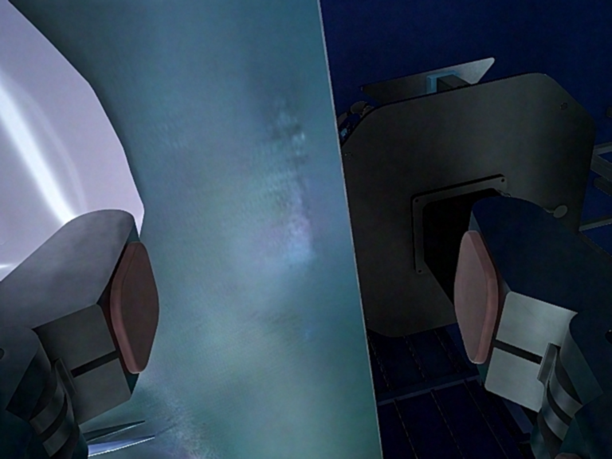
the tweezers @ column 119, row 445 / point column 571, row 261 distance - 296 mm
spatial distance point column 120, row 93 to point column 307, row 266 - 128 mm
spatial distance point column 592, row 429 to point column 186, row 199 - 192 mm
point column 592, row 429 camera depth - 74 mm
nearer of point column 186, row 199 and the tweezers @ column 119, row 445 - point column 186, row 199
